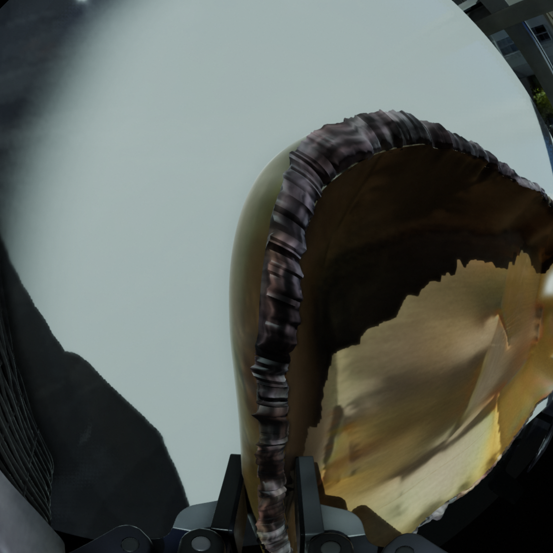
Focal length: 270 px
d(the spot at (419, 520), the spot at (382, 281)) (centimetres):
18.8
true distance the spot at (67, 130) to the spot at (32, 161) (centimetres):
2.2
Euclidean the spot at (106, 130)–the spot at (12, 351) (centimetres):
11.2
